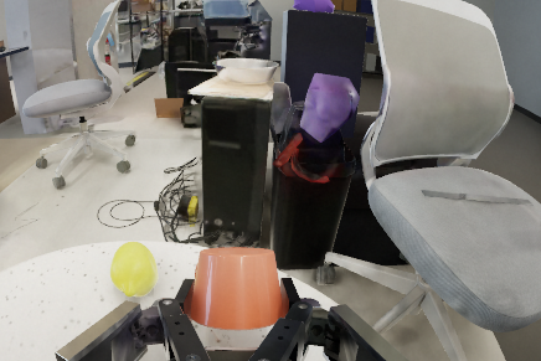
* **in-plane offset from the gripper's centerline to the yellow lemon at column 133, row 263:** Left 8.2 cm, up 0.8 cm
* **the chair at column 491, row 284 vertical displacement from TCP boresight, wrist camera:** Down 10.7 cm
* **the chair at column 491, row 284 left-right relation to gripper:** Right
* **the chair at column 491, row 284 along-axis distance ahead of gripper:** 16.5 cm
